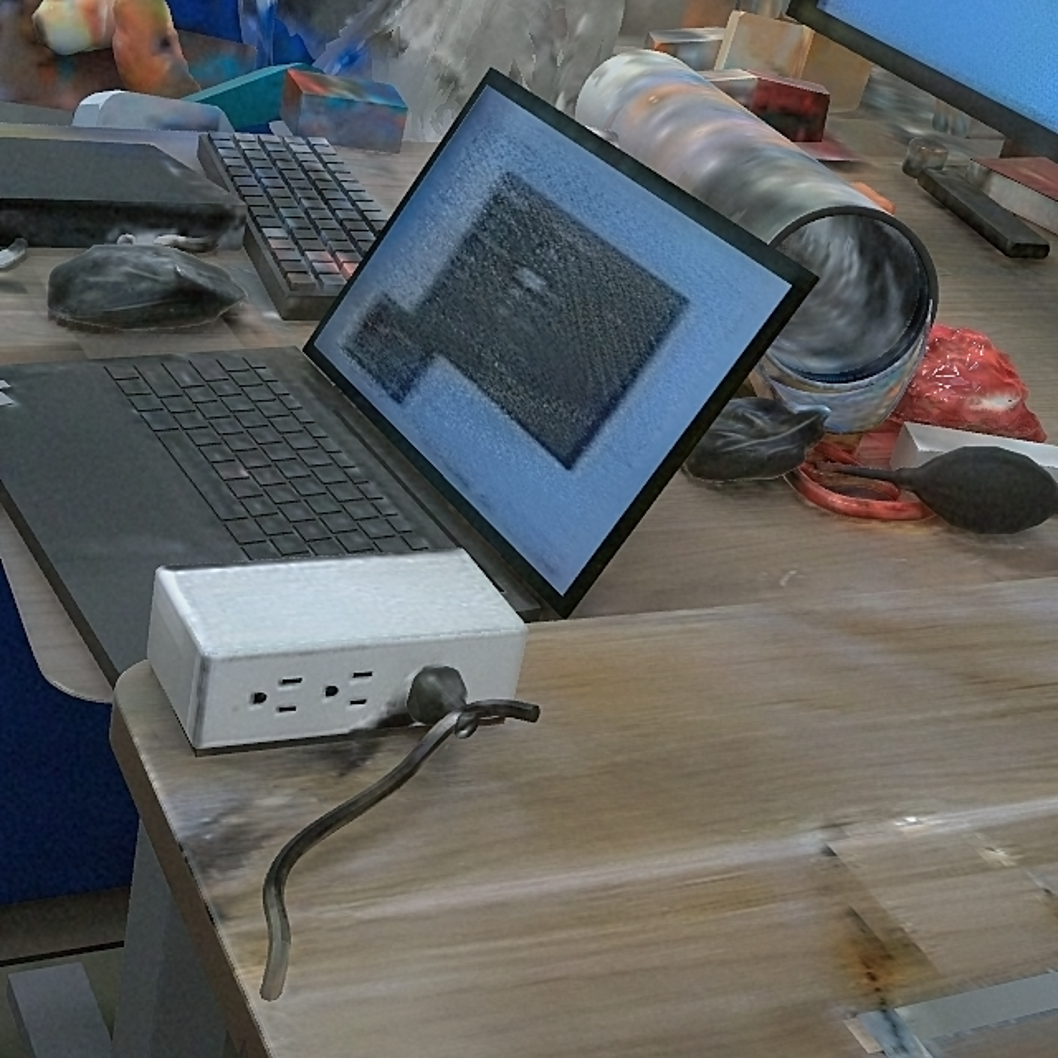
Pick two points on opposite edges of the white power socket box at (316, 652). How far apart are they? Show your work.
Actual span ≈ 15.1 cm
Edge pixels: (150, 663), (525, 640)
Span in pixels = √((525 - 150)² + (663 - 640)²) = 376 px
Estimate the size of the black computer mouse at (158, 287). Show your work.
Actual span ≈ 12.1 cm
Edge pixels: (48, 287), (243, 287)
Span in pixels = 243 - 48 = 195 px
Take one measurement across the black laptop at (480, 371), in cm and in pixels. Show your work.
Actual span ≈ 37.9 cm
Edge pixels: (71, 621), (730, 220)
Span in pixels = √((730 - 71)² + (621 - 220)²) = 771 px
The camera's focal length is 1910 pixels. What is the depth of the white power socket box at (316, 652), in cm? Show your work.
Distance = focal length · actual span / span in pixels = 1910 · 15.1 / 376 = 76.7 cm
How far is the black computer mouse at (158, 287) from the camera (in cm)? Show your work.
Distance = focal length · actual span / span in pixels = 1910 · 12.1 / 195 = 118.5 cm
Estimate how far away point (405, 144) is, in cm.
160.8
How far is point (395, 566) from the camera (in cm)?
80.6
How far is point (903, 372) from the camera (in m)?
1.190
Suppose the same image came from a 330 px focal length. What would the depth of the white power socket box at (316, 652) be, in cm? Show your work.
Distance = focal length · actual span / span in pixels = 330 · 15.1 / 376 = 13.3 cm
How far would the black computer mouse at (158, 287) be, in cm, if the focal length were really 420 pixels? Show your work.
Distance = focal length · actual span / span in pixels = 420 · 12.1 / 195 = 26.1 cm
